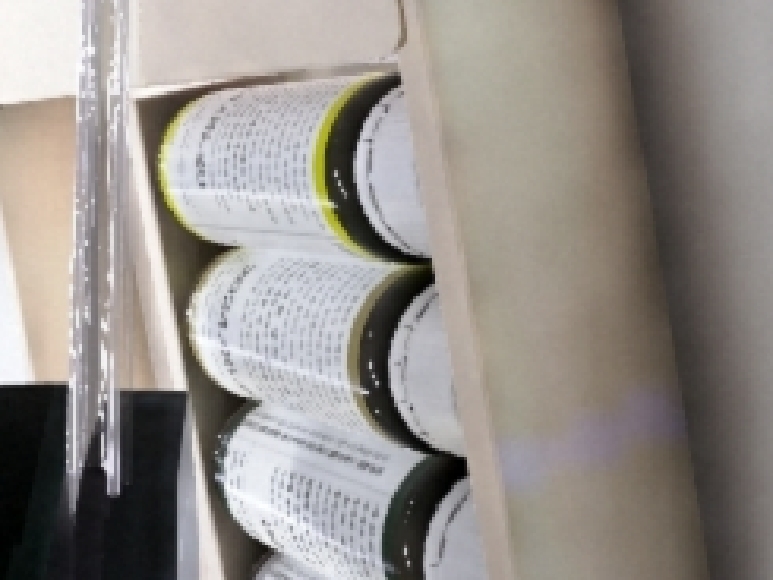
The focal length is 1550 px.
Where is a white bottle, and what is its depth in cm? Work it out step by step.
Position in the image: (247, 140)
Endpoints: (278, 85), (297, 251)
Size in the image = √((297 − 278)² + (251 − 85)²) = 167 px
True size ≈ 2.3 cm
Distance from the camera = focal length × true size / size in the image = 1550 × 2.3 / 167 = 21.3 cm
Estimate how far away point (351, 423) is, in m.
0.196
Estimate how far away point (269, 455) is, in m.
0.223
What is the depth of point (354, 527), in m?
0.197
